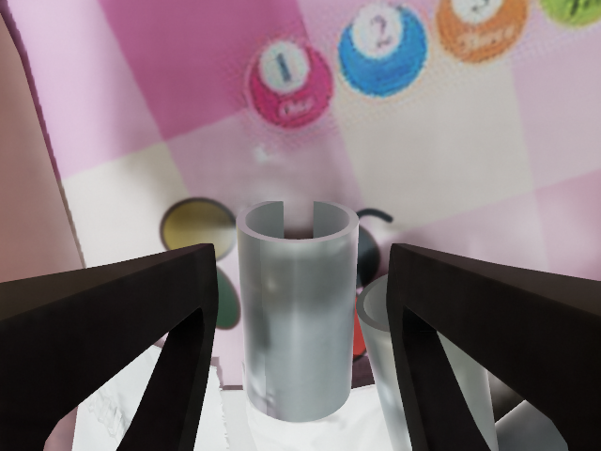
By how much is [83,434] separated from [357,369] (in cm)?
7.4

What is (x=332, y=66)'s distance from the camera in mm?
99

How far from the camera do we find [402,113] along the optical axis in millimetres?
103

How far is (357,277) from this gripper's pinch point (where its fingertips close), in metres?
0.026

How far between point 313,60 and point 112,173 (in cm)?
5.2

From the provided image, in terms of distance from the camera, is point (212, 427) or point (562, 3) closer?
point (562, 3)

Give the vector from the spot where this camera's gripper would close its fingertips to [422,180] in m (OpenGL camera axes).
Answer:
(0.027, 0.020, -0.012)

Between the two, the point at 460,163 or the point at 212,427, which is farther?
the point at 212,427

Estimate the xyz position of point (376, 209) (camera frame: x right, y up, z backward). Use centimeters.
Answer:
(1.8, 0.4, -11.1)

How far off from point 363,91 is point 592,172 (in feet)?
0.181

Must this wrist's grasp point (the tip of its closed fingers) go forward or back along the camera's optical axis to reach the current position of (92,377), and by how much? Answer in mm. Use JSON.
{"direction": "back", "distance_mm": 53}

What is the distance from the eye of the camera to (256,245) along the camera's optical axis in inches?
3.63

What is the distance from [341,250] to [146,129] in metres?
0.051

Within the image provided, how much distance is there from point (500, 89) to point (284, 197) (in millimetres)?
52

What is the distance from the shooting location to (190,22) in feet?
0.317

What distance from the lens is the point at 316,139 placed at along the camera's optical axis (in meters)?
0.105

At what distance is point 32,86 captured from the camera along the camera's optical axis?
4.01 inches

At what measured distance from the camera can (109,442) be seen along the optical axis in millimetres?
125

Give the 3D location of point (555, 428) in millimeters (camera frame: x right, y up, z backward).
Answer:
(60, -48, -111)

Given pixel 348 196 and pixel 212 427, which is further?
pixel 212 427

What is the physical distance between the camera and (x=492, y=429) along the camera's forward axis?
0.363ft

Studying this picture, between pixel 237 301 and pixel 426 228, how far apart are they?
0.051 metres

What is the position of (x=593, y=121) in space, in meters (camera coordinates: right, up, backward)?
(0.063, 0.022, -0.103)

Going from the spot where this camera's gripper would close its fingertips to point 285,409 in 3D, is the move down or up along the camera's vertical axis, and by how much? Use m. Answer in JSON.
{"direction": "down", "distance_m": 0.031}

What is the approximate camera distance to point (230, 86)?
101mm
